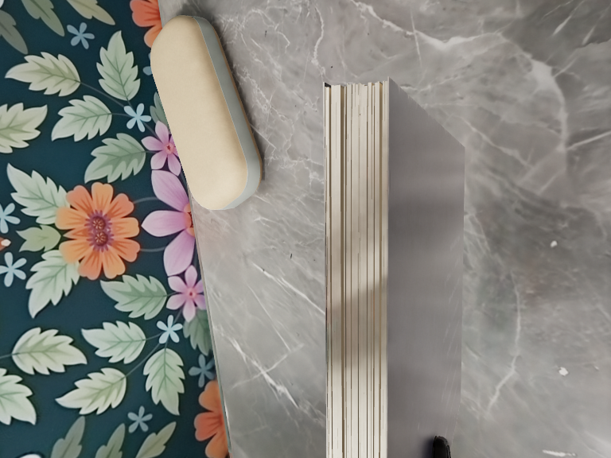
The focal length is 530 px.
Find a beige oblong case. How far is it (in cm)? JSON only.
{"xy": [193, 72], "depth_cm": 46.1}
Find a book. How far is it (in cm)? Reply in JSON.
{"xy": [391, 289], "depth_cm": 10.6}
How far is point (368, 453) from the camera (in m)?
0.107
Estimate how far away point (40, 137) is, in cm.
55.1
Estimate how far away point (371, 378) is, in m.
0.106
